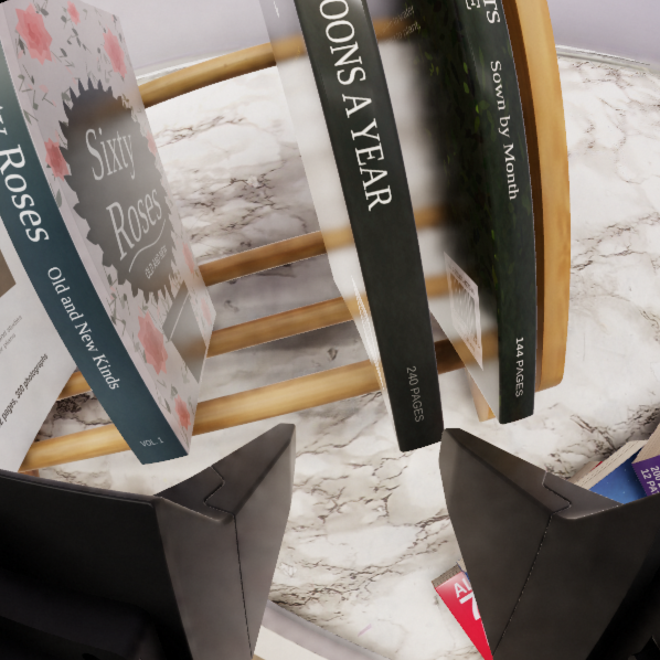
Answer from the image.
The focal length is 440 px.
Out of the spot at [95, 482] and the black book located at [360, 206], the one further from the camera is the spot at [95, 482].
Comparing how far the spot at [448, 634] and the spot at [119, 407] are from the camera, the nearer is the spot at [119, 407].
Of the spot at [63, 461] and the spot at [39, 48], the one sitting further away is the spot at [63, 461].
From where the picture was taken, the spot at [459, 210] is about 13 cm away.
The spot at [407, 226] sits 10 cm from the camera.
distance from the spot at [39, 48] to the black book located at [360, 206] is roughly 13 cm
